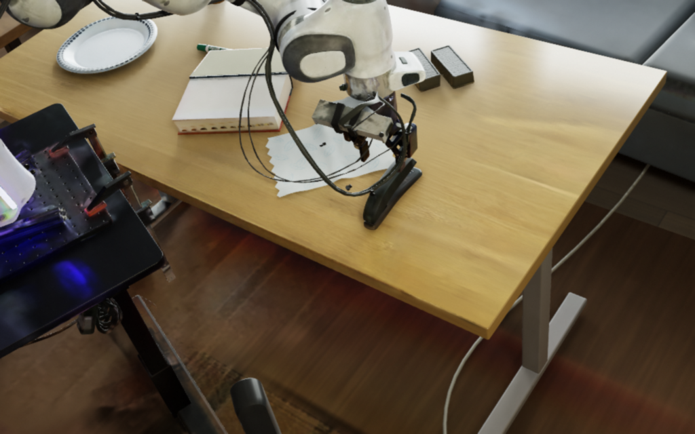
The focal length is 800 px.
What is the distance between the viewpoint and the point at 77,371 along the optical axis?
90.58 inches

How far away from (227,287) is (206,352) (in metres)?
0.238

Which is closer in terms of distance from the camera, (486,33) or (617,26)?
(486,33)

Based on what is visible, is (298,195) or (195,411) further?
(195,411)

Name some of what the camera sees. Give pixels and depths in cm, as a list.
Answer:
- rectangular block (455, 76): 171.4 cm
- white plate (81, 49): 208.6 cm

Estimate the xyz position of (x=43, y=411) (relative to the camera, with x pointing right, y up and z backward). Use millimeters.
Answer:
(-840, -538, -2220)

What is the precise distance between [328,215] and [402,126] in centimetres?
29.0

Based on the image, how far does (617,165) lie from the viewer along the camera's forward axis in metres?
2.552

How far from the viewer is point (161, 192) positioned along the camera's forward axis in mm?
2662

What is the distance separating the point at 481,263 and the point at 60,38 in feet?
4.510

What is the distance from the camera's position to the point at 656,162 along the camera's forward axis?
236.8cm

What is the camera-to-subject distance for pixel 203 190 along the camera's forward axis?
1.624m

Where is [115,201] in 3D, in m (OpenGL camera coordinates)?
(-0.433, 0.029, -1.503)

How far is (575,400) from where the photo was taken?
200.6 centimetres

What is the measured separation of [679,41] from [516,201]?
3.529 ft

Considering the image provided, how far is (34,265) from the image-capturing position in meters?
1.416

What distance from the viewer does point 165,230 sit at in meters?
2.654
